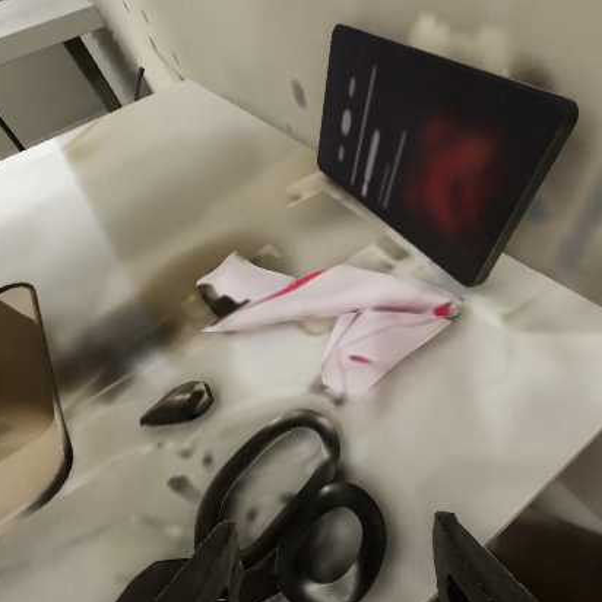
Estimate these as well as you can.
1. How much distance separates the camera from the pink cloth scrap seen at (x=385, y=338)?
Somewhere near 158 mm.
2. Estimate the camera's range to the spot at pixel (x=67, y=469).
The spot at pixel (x=67, y=469) sits about 165 mm away.
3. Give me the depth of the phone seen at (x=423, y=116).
It's 174 mm away.
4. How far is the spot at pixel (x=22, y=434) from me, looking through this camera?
The depth is 179 mm.
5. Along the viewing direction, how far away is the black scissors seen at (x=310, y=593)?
Maybe 98 mm.
